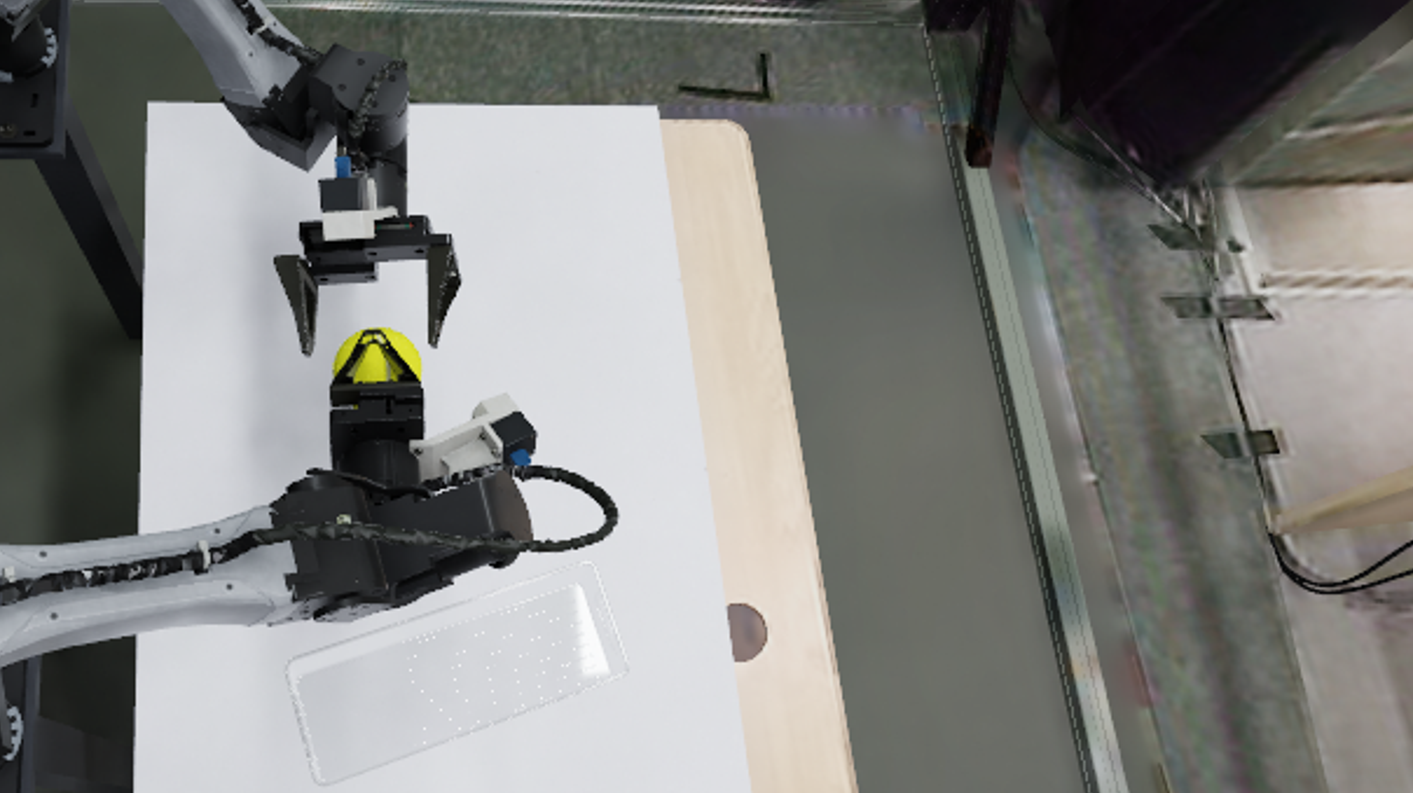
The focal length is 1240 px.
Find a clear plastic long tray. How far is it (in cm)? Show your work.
Position in the image: (394, 679)
Endpoints: (299, 730), (617, 624)
Apparent size = √((617 - 299)² + (730 - 624)²) = 335 px
True size ≈ 27.4 cm
Distance from the camera = focal length × true size / apparent size = 1240 × 27.4 / 335 = 101.4 cm
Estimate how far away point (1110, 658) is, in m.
1.96
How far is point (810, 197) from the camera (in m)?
2.14
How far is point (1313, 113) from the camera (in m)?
2.16
